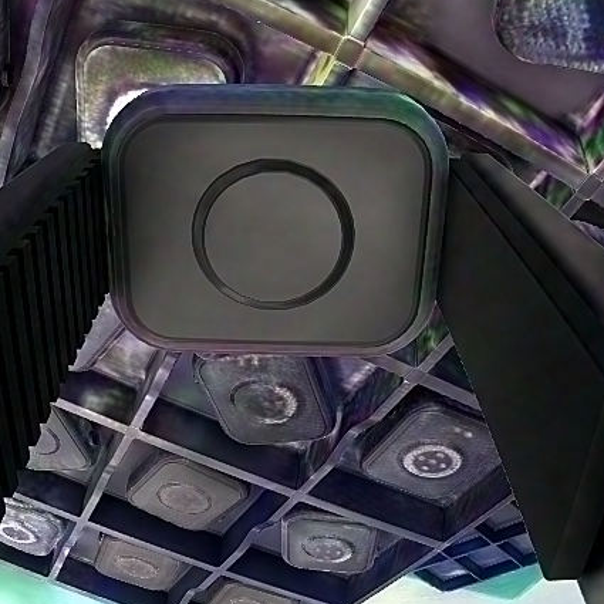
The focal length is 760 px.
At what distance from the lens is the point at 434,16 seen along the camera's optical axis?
159 millimetres

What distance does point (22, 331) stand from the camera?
69 millimetres

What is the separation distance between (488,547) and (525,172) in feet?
2.666

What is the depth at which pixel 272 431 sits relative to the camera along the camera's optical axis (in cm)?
24.7

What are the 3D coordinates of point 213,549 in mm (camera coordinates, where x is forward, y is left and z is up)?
(314, 37, -107)

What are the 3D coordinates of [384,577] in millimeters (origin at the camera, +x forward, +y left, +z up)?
(305, -36, -116)

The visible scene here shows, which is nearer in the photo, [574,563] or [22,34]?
[574,563]

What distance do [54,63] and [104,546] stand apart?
227 mm

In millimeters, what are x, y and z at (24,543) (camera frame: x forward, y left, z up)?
(331, 131, -115)

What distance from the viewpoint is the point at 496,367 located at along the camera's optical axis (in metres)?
0.078

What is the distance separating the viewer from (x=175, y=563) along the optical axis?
322mm

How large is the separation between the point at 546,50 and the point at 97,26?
0.102m

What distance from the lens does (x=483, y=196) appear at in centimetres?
8.9

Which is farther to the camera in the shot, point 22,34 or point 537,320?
point 22,34

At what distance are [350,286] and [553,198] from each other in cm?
9.1

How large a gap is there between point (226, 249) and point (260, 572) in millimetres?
249

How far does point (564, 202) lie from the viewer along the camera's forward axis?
170 mm

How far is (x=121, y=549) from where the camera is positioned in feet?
1.049

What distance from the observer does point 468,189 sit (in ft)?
0.303
